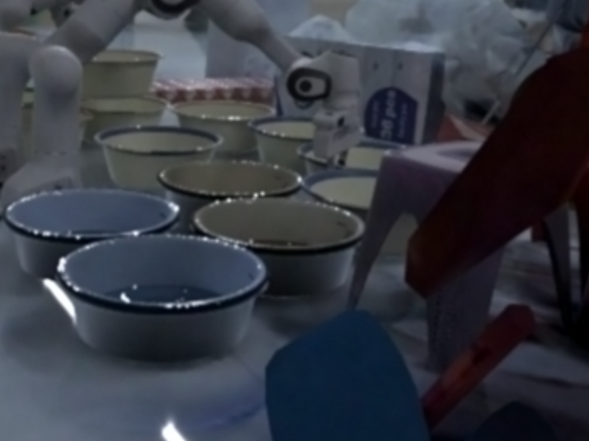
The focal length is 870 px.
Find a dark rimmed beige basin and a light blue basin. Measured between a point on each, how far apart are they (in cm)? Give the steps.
Dark rimmed beige basin: at (294, 260), depth: about 160.2 cm
Light blue basin: at (121, 312), depth: about 129.9 cm
Gap across the image: about 28.0 cm
Depth gap = 160.2 - 129.9 = 30.3 cm
Total distance = sqrt(gap across the image^2 + depth gap^2) = sqrt(28.0^2 + 30.3^2) = 41.3 cm
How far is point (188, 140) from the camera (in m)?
2.593
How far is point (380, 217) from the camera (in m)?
1.472
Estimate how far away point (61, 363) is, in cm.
136.1
